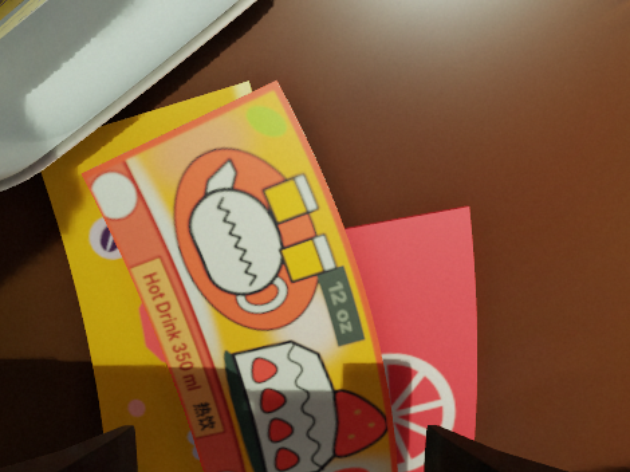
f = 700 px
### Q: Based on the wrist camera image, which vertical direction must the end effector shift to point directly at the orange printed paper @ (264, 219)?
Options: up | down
up

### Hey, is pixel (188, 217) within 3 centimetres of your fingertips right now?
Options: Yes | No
No

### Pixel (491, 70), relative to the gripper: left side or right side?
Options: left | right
right

